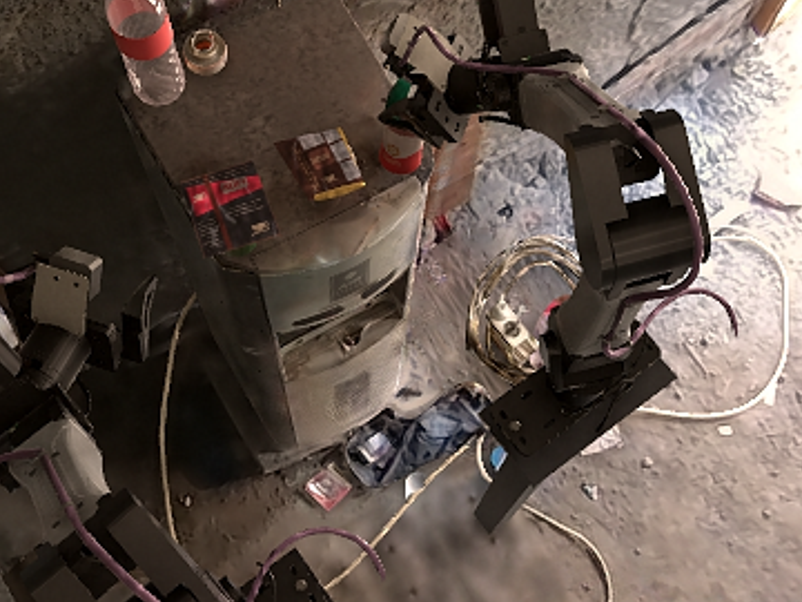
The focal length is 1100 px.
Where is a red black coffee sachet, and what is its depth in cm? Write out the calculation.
Pixel: (226, 219)
Endpoints: (192, 221), (267, 196)
Apparent size = sqrt((267 - 192)^2 + (221 - 196)^2) = 79 px
Physical size: about 8.8 cm
Depth = focal length * physical size / apparent size = 1100 * 8.8 / 79 = 122.5 cm
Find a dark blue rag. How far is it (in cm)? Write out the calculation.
Pixel: (431, 438)
Endpoints: (347, 465), (489, 396)
Apparent size = sqrt((489 - 347)^2 + (465 - 396)^2) = 158 px
Physical size: about 33.7 cm
Depth = focal length * physical size / apparent size = 1100 * 33.7 / 158 = 234.6 cm
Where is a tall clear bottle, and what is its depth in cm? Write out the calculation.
Pixel: (150, 70)
Endpoints: (120, 53), (173, 35)
Apparent size = sqrt((173 - 120)^2 + (53 - 35)^2) = 56 px
Physical size: about 6.4 cm
Depth = focal length * physical size / apparent size = 1100 * 6.4 / 56 = 125.7 cm
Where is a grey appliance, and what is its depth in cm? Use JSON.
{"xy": [317, 360], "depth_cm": 177.3}
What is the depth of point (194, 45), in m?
1.362
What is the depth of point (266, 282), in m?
1.331
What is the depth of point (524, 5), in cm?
107.2
